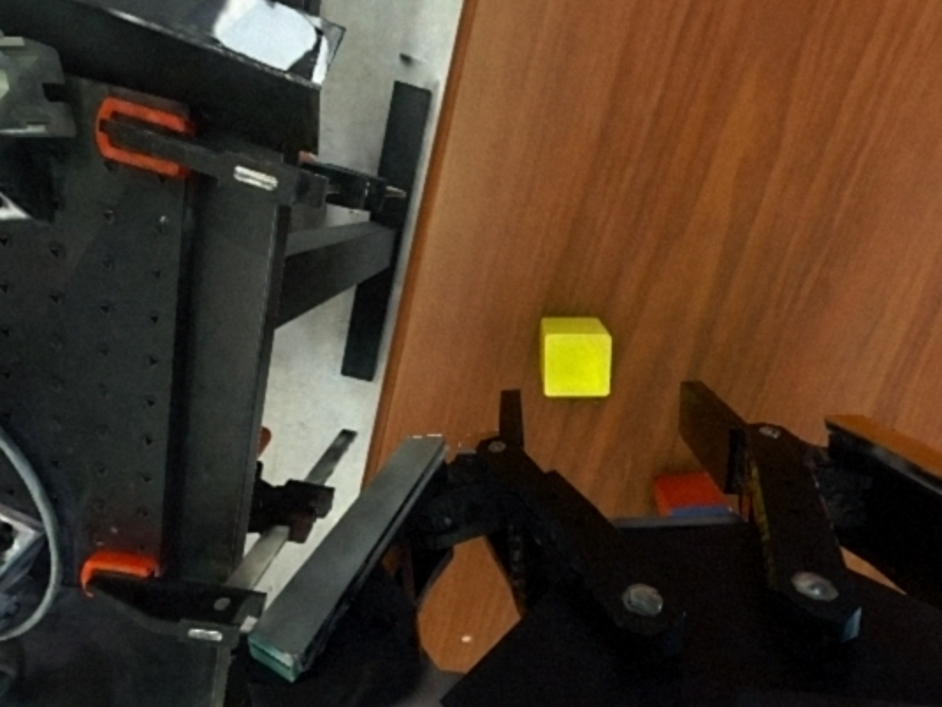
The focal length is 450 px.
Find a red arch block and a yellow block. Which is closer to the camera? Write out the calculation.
Red arch block: pixel (672, 491), depth ≈ 22.9 cm
Yellow block: pixel (577, 350), depth ≈ 19.3 cm
Compare the depths: 19.3 < 22.9
Closer: yellow block
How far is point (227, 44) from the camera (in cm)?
21.3
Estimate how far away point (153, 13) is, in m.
0.209
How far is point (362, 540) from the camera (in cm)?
8.0
